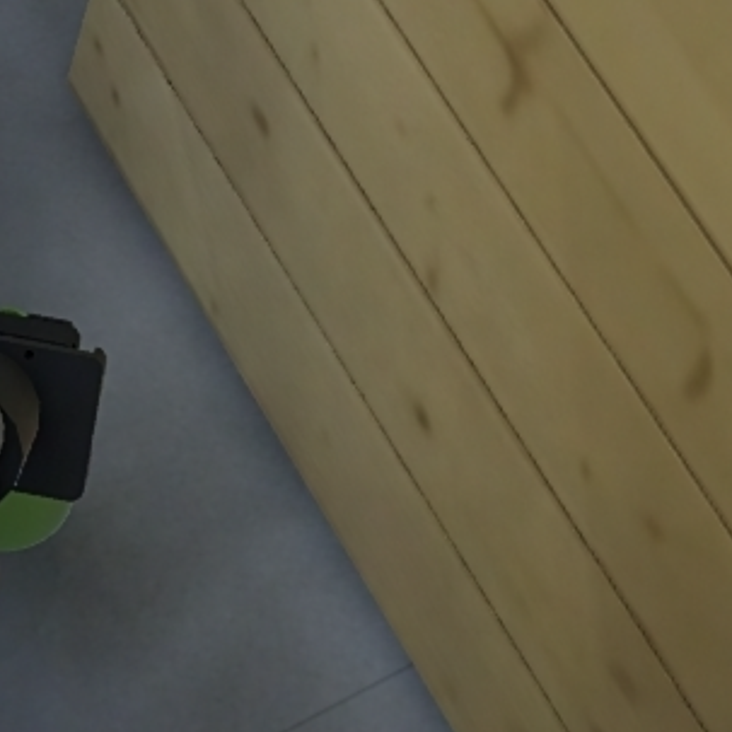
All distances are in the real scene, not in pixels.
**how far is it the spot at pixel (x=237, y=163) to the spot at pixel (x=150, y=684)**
Approx. 0.8 ft.

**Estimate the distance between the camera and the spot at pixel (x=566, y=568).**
Approx. 4.3 ft.

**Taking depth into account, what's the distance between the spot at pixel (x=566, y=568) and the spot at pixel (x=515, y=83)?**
Approx. 0.7 ft.

